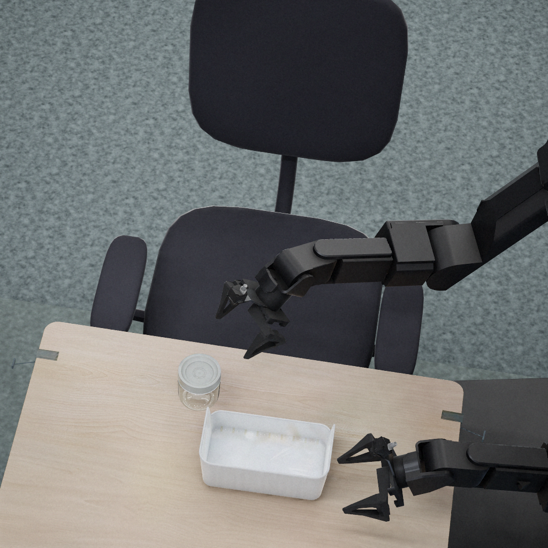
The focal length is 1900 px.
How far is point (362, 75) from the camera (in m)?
3.807
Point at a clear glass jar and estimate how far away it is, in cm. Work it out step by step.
Location: (197, 404)
Edge pixels: (178, 395), (218, 396)
Span in pixels = sqrt((218 - 178)**2 + (396 - 395)**2) = 40 px
True span ~ 7.4 cm
Distance from the camera = focal length * true span / span in pixels = 1900 * 7.4 / 40 = 351.5 cm
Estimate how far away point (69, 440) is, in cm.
349.2
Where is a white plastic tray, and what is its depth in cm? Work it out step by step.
Location: (245, 458)
Edge pixels: (199, 445), (330, 463)
Span in pixels = sqrt((330 - 199)**2 + (463 - 445)**2) = 132 px
True span ~ 23.8 cm
Distance from the camera = focal length * true span / span in pixels = 1900 * 23.8 / 132 = 342.6 cm
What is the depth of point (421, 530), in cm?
341.4
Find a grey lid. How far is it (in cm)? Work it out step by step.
Location: (193, 379)
Edge pixels: (177, 373), (221, 373)
Span in pixels = 221 - 177 = 44 px
True span ~ 7.9 cm
Distance from the camera = focal length * true span / span in pixels = 1900 * 7.9 / 44 = 341.1 cm
